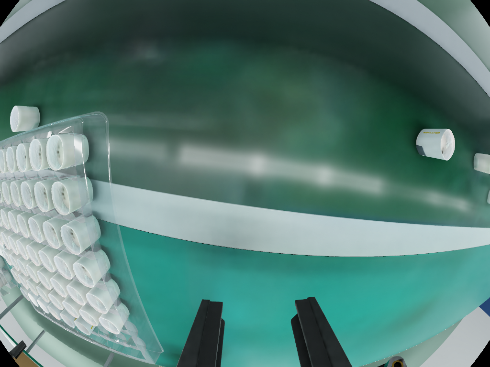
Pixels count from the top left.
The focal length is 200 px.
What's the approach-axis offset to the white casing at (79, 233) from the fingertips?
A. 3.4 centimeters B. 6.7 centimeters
A
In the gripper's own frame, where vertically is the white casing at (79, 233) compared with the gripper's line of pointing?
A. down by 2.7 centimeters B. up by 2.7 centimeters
B
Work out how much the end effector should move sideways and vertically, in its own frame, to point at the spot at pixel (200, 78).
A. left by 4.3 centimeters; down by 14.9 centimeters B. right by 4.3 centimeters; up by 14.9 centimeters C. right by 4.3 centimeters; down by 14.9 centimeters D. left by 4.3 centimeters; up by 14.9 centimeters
D
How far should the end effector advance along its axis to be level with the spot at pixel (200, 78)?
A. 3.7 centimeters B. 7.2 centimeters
B
